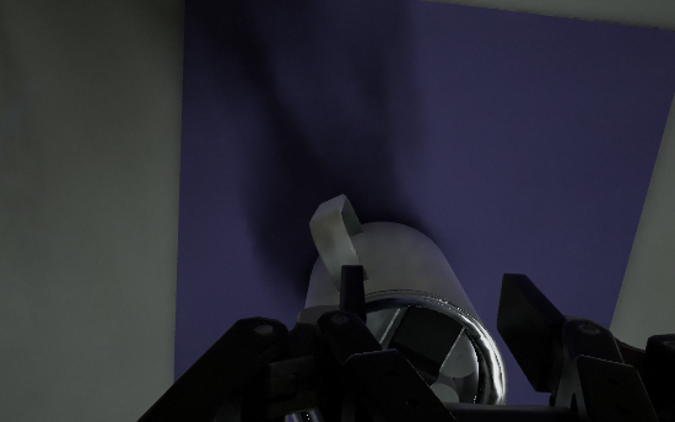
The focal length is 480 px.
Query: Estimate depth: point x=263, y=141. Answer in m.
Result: about 0.267 meters
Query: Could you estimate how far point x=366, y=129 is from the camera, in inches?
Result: about 10.4 inches
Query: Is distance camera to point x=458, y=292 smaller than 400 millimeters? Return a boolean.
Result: true
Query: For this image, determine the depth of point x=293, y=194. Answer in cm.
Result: about 27.4 centimeters
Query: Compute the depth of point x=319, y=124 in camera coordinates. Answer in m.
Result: about 0.264 meters
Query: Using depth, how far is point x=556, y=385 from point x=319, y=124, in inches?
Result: about 7.1 inches
